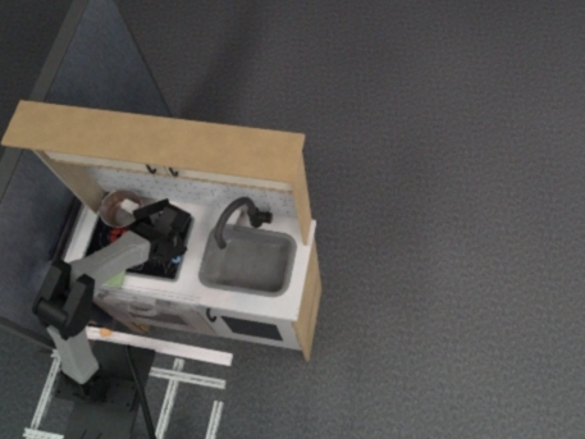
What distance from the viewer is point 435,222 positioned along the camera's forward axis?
2254 mm

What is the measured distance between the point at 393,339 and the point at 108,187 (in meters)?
1.113

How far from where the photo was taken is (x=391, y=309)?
2130mm

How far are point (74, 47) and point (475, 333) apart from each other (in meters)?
1.610

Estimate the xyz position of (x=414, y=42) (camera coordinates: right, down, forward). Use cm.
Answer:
(55.2, -80.2, 262.0)

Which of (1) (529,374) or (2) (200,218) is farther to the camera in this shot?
(1) (529,374)

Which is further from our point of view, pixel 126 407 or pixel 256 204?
pixel 256 204

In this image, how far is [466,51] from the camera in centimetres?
257.5

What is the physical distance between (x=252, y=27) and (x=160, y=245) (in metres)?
1.727

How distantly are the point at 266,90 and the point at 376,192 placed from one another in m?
0.699

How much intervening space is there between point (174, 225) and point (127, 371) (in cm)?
40.1

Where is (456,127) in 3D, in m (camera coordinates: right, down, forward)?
(0.688, -0.387, 2.420)

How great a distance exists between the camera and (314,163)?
7.904ft

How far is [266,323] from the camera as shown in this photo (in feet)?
5.342

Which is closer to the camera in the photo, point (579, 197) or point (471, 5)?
point (579, 197)

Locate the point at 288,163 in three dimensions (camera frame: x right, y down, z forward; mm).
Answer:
(-8, -115, 1180)

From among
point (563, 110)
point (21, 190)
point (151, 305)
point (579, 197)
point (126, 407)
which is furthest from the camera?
point (563, 110)

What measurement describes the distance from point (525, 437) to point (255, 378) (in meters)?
0.931

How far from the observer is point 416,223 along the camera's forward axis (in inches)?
88.94

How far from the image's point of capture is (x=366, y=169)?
2.375 m

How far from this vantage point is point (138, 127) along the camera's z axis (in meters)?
1.248

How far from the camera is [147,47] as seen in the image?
2.741 m

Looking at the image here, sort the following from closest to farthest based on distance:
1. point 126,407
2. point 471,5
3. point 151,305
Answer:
point 126,407
point 151,305
point 471,5
